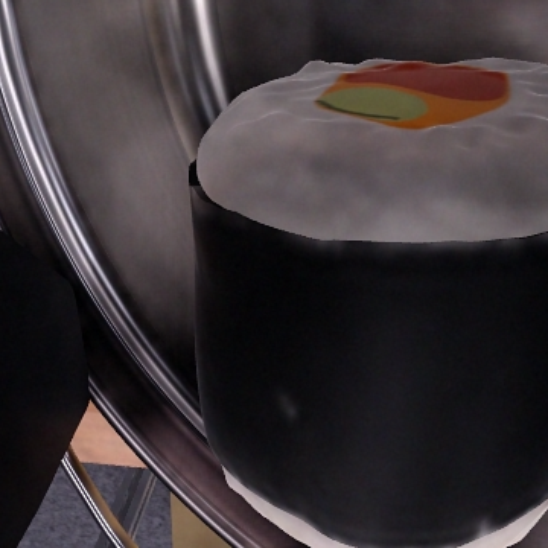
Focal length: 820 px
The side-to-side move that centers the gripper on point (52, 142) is 25 mm to the left.
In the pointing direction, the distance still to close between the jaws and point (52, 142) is 8 mm.
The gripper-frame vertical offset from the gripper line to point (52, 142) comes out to 15 mm up.
